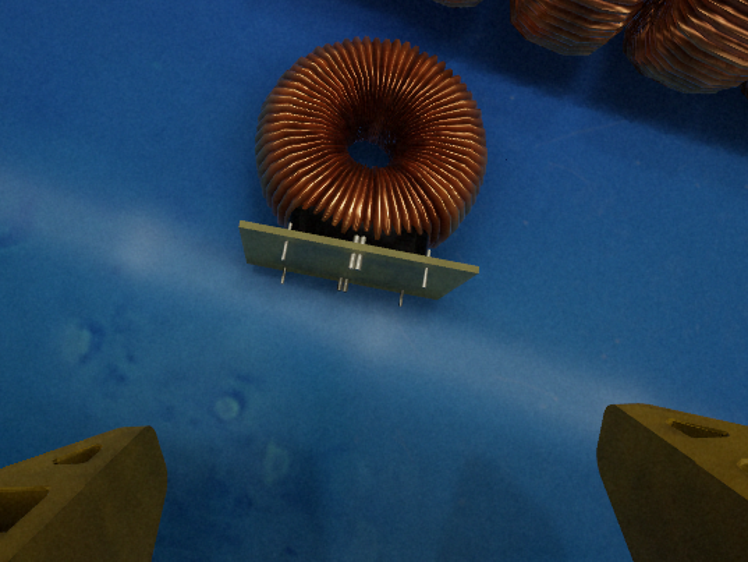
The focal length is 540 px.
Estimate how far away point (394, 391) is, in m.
0.136
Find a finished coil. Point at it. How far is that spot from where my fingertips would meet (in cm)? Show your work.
Where the fingertips would meet: at (374, 440), depth ≈ 9.3 cm
Finished coil: at (387, 229), depth ≈ 11.6 cm
Forward = object depth - fingertip depth = 11.6 - 9.3 = 2.3 cm
Right of the fingertips ≈ 0.5 cm
Down from the fingertips ≈ -3.7 cm
Distance = √(forward² + right² + down²) = √(2.3² + 0.5² + (-3.7)²) = 4.4 cm
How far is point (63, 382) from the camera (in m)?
0.131
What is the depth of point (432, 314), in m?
0.140
